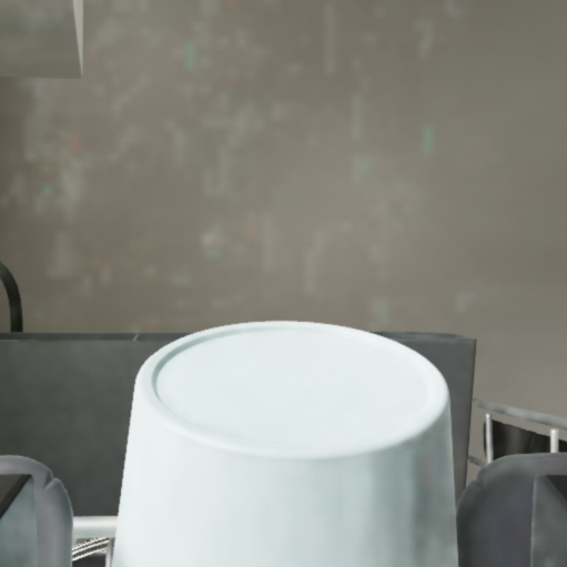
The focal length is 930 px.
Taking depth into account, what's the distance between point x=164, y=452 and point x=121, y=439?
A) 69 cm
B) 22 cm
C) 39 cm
C) 39 cm
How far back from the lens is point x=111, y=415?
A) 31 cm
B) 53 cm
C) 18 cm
B) 53 cm
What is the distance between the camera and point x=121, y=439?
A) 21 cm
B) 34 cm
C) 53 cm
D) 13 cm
C) 53 cm
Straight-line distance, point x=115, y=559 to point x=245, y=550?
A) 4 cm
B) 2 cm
A) 4 cm
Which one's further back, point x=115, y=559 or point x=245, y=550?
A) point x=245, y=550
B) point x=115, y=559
B) point x=115, y=559
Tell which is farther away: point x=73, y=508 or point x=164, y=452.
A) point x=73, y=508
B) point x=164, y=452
A) point x=73, y=508
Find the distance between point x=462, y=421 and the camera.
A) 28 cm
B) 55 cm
B) 55 cm
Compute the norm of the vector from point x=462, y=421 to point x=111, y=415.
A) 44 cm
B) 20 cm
B) 20 cm
